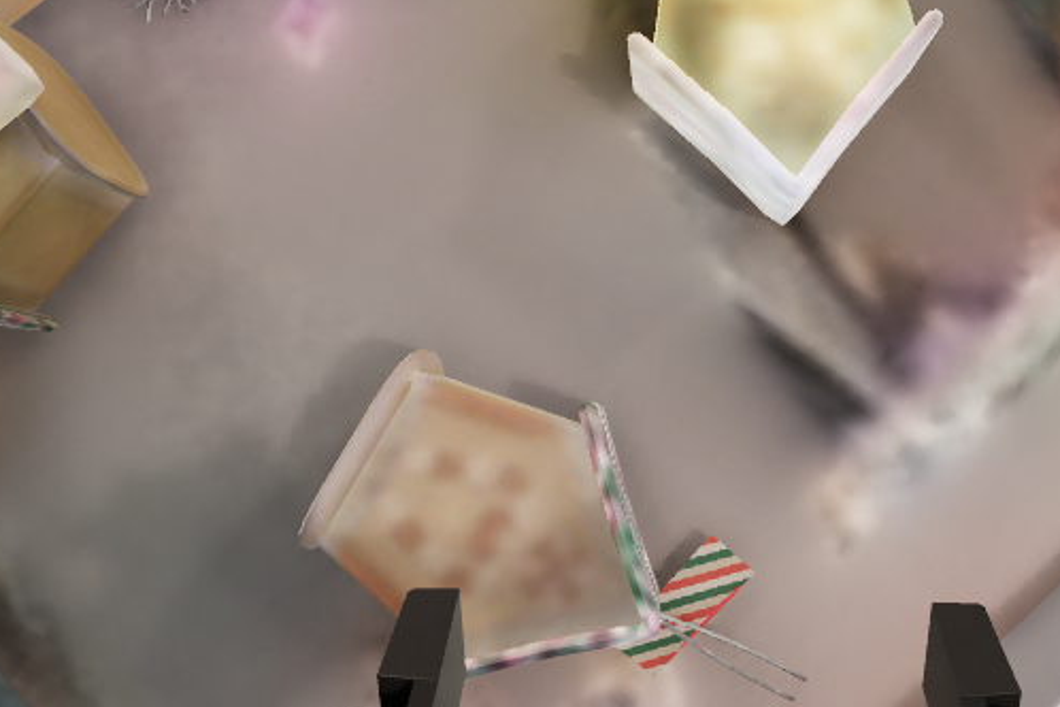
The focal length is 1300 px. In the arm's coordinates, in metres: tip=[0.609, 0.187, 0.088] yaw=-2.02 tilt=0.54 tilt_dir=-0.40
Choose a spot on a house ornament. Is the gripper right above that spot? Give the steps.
House ornament: at (441, 465)
Going straight down, the gripper lands at: (686, 573)
Offset right in the picture ≈ -0.055 m
Offset up in the picture ≈ 0.025 m
Picture right, in the arm's axes = (cos(yaw), sin(yaw)) = (cos(-2.02), sin(-2.02)) = (-0.434, -0.901)
Picture up, in the arm's axes = (-sin(yaw), cos(yaw)) = (0.901, -0.434)
Move = offset right × picture right + offset up × picture up = -0.055 × (-0.434, -0.901) + 0.025 × (0.901, -0.434) = (0.046, 0.039) m
New position = tip + move = (0.609, 0.187) + (0.046, 0.039) = (0.655, 0.226) m
Length of the move = √(0.046² + 0.039²) = 0.060 m
Lined up (within 0.02 m)? 0.060 ≥ 0.02, so no
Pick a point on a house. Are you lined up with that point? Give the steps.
House: at (818, 33)
Going straight down, the gripper lands at: (686, 573)
Offset right in the picture ≈ 0.025 m
Offset up in the picture ≈ 0.125 m
Picture right, in the arm's axes = (cos(yaw), sin(yaw)) = (cos(-2.02), sin(-2.02)) = (-0.434, -0.901)
Picture up, in the arm's axes = (-sin(yaw), cos(yaw)) = (0.901, -0.434)
Move = offset right × picture right + offset up × picture up = 0.025 × (-0.434, -0.901) + 0.125 × (0.901, -0.434) = (0.102, -0.077) m
New position = tip + move = (0.609, 0.187) + (0.102, -0.077) = (0.711, 0.110) m
Length of the move = √(0.102² + (-0.077)²) = 0.128 m
Lined up (within 0.02 m)? 0.128 ≥ 0.02, so no
